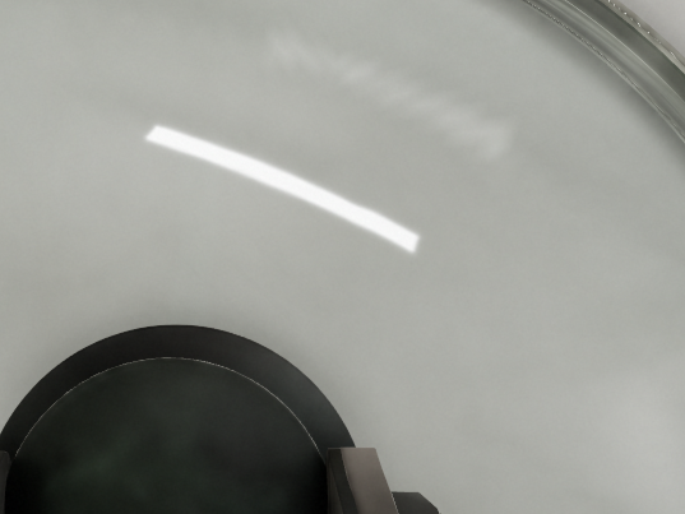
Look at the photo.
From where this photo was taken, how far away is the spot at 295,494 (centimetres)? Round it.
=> Around 14 centimetres.
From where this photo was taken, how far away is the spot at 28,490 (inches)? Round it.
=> 5 inches or so.
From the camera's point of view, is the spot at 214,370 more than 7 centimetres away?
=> Yes.
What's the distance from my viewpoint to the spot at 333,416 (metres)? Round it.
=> About 0.17 metres from the camera.
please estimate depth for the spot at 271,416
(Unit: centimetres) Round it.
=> Approximately 14 centimetres.
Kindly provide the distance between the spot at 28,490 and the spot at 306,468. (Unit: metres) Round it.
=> 0.04 metres
